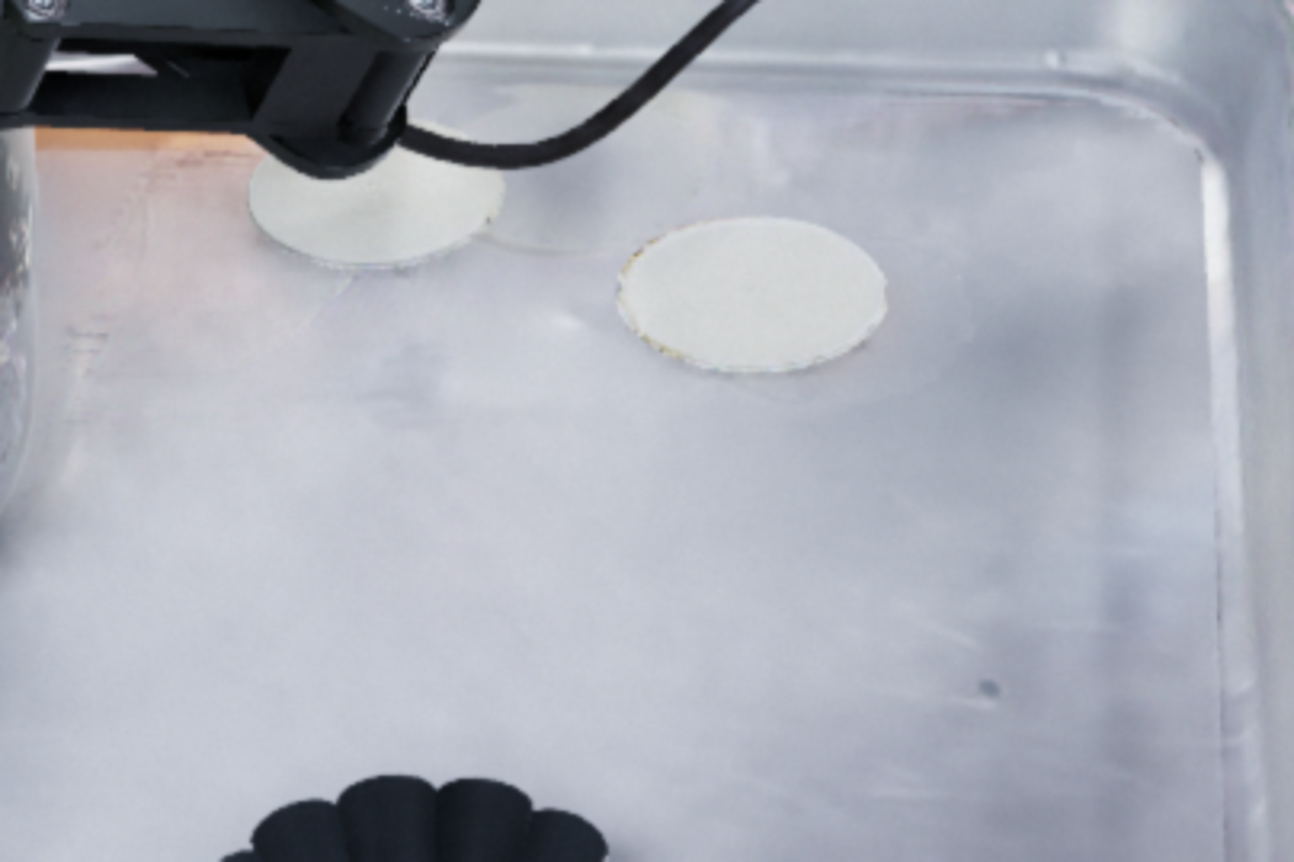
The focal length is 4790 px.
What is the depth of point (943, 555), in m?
0.772
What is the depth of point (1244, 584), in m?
0.760
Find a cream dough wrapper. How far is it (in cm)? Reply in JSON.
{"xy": [741, 283], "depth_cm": 82.8}
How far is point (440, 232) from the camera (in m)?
0.841
